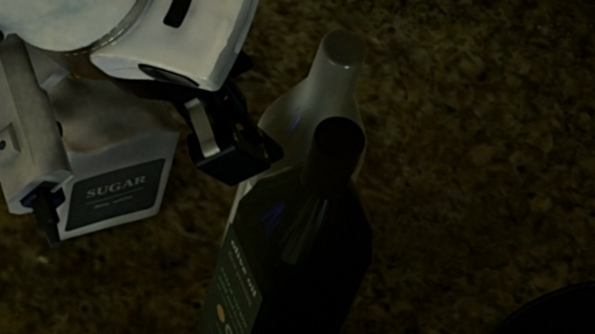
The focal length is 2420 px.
shallower of the point at (x=527, y=55) and the bottle at (x=347, y=143) ... bottle at (x=347, y=143)
the point at (x=445, y=48) z distance from camera (m) ... 1.91
the point at (x=584, y=88) distance from viewpoint (m) ... 1.91
the point at (x=6, y=233) distance from lens (m) ... 1.75
